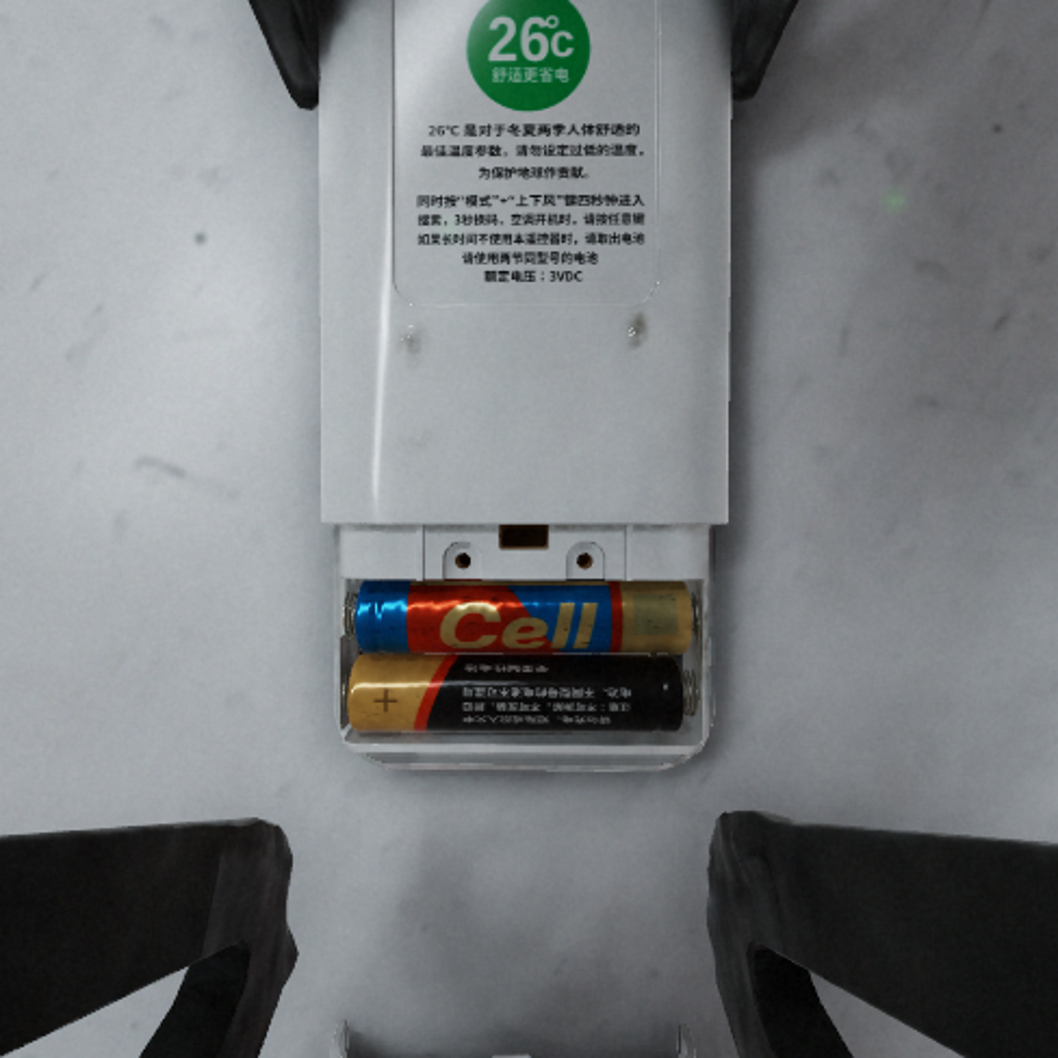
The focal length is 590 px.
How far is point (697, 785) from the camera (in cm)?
9.3
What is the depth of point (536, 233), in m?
0.072
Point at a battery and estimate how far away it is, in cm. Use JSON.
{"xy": [436, 692], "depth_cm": 7.6}
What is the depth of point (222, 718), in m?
0.093
